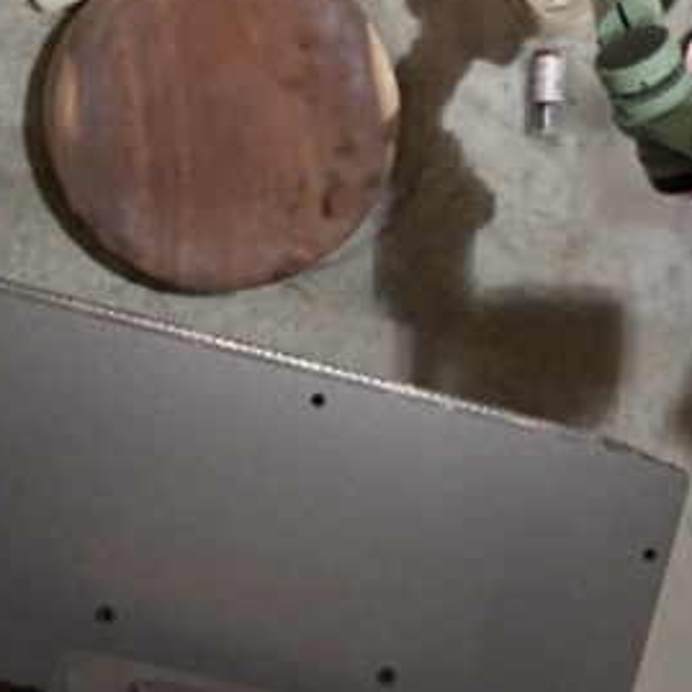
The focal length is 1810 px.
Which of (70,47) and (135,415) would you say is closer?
(135,415)

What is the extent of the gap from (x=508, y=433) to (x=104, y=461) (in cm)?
26.2

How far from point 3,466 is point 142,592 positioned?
0.12 metres

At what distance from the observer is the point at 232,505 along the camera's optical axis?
1163mm

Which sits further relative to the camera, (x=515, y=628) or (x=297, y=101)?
(x=297, y=101)

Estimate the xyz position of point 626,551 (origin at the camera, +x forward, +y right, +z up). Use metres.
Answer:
(1.223, 0.188, -0.138)

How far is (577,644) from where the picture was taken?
1223mm

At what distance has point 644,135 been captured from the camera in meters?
1.17

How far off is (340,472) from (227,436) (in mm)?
78

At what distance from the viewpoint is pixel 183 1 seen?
143.0cm

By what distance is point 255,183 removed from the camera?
1.46 meters

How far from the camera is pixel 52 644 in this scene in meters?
1.15

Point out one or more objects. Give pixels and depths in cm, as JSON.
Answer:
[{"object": "round wooden board", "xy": [245, 122], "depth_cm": 145.1}]

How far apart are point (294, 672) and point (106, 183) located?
17.63 inches

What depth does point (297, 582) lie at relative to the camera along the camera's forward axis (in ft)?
3.87

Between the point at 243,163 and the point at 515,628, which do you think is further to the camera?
the point at 243,163

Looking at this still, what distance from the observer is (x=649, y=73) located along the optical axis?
3.755 ft

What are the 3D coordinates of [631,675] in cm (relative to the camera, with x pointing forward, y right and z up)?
(123.4, 19.3, -22.1)
